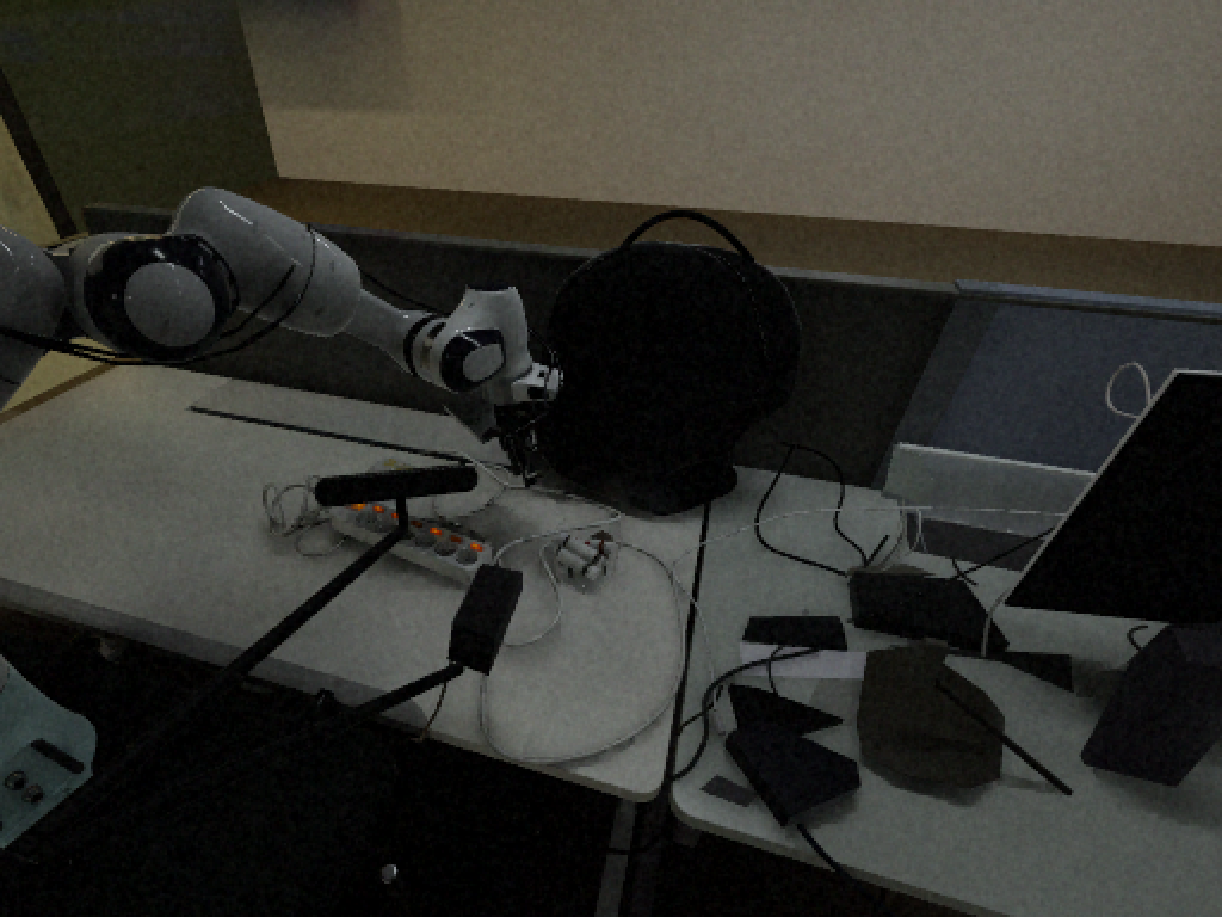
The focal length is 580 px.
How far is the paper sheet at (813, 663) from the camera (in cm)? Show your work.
Actual span ≈ 14.0 cm
Edges: (770, 662), (866, 665)
Span in the image = √((866 − 770)² + (665 − 662)²) = 96 px
Distance from the camera = focal length × actual span / span in the image = 580 × 14.0 / 96 = 84.6 cm
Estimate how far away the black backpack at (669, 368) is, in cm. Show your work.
Actual span ≈ 42.5 cm
Edges: (556, 298), (758, 424)
Span in the image = √((758 − 556)² + (424 − 298)²) = 238 px
Distance from the camera = focal length × actual span / span in the image = 580 × 42.5 / 238 = 103.6 cm
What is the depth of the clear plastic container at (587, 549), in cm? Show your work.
Actual span ≈ 13.4 cm
Edges: (587, 515), (587, 591)
Span in the image = 591 − 515 = 76 px
Distance from the camera = focal length × actual span / span in the image = 580 × 13.4 / 76 = 102.3 cm
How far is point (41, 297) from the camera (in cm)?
47.3
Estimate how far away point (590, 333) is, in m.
0.999
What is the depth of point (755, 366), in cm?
96.9
